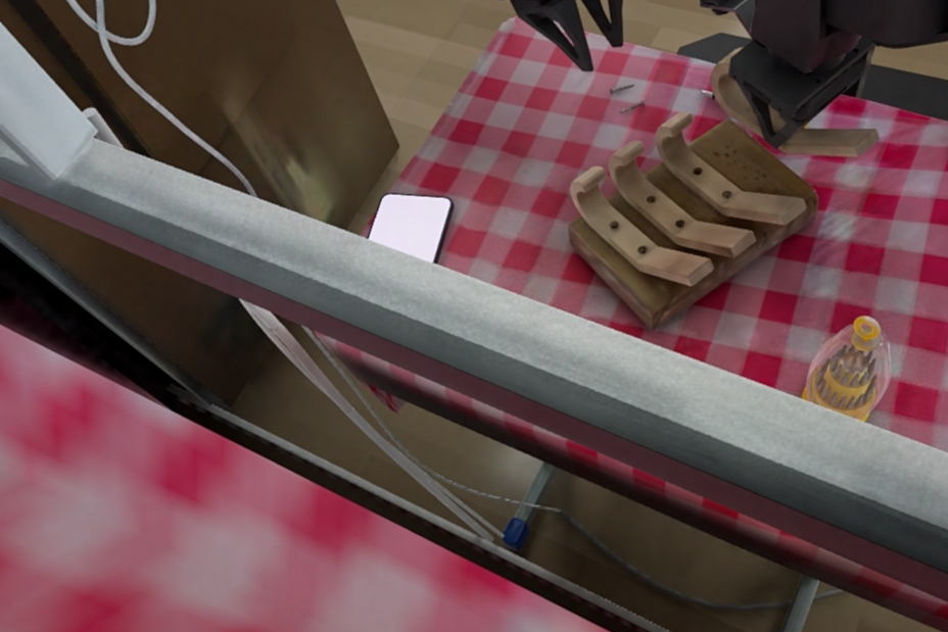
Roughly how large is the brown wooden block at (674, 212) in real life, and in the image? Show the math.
Real span ~ 19.3 cm
Opposite edges: (593, 269), (767, 149)
Apparent span = sqrt((767 - 593)**2 + (269 - 149)**2) = 211 px
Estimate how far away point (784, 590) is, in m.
1.33
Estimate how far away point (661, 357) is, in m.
0.43
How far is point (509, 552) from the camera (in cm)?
137.1
